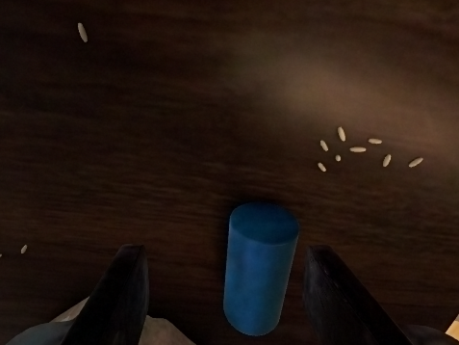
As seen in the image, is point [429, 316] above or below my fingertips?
below
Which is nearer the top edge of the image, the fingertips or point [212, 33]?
point [212, 33]
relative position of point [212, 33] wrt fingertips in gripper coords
left: 0.00 m; up: 0.08 m; forward: 0.03 m
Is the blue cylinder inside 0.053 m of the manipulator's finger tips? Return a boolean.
true
